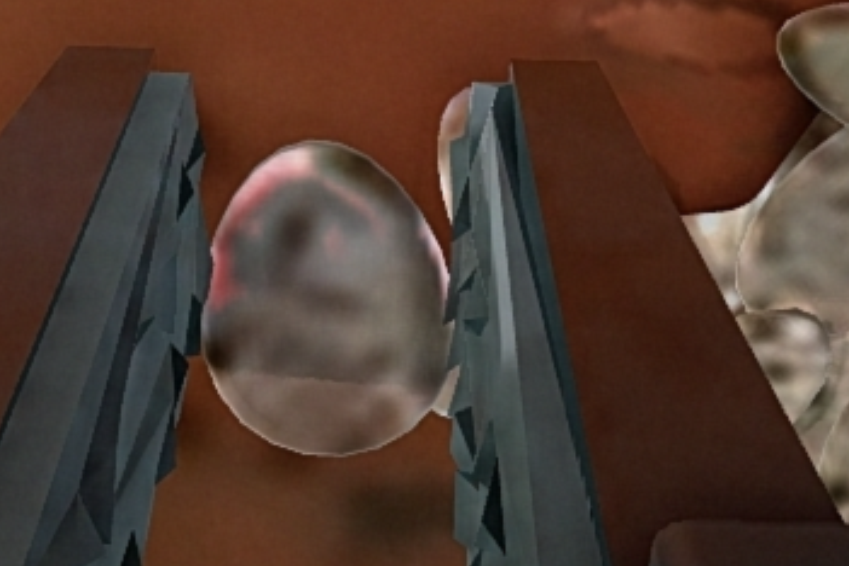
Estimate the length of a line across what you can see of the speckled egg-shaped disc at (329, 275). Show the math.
Real span: about 1.7 cm
Opposite edges: (320, 454), (337, 142)
Apparent span = sqrt((337 - 320)^2 + (454 - 142)^2) = 312 px
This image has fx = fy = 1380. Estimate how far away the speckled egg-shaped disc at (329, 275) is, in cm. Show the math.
Depth = focal length * real span / apparent span = 1380 * 1.7 / 312 = 7.5 cm
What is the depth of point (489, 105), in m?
0.066
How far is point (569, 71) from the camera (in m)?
0.068
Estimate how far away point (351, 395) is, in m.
0.075
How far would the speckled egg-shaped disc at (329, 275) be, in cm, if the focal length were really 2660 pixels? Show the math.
Depth = focal length * real span / apparent span = 2660 * 1.7 / 312 = 14.5 cm
